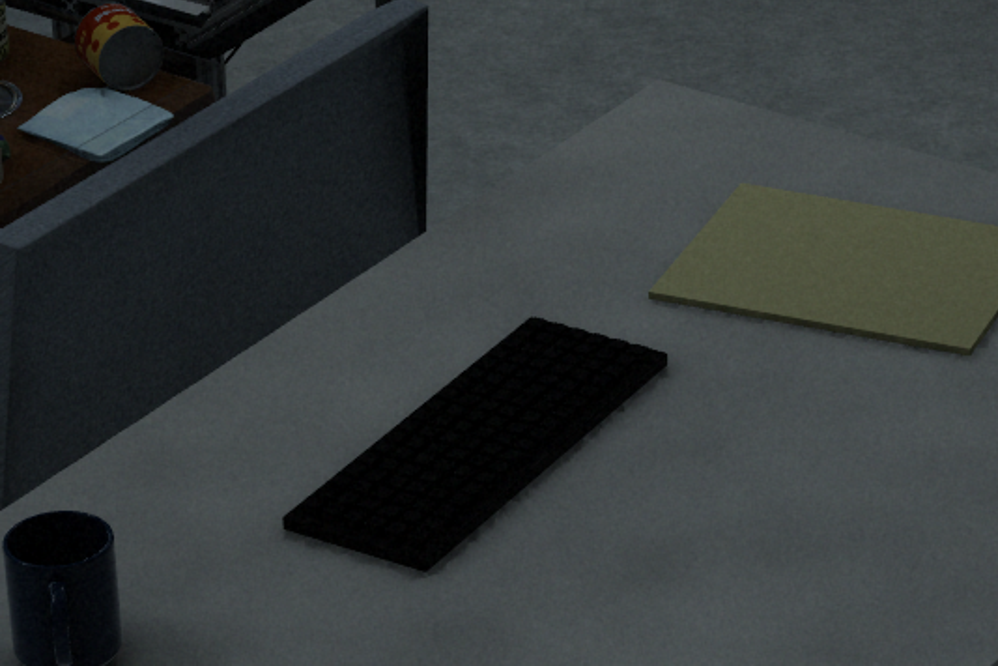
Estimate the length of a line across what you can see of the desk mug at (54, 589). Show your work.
Actual size ≈ 7.9 cm
Edges: (7, 594), (117, 584)
Size in the image = sqrt((117 - 7)^2 + (594 - 584)^2) = 110 px
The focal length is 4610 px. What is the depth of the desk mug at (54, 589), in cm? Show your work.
Depth = focal length * actual size / size in the image = 4610 * 7.9 / 110 = 331.1 cm
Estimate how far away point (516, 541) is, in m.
3.48
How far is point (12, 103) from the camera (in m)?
4.23
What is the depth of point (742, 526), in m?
3.49
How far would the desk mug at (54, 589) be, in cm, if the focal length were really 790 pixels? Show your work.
Depth = focal length * actual size / size in the image = 790 * 7.9 / 110 = 56.7 cm
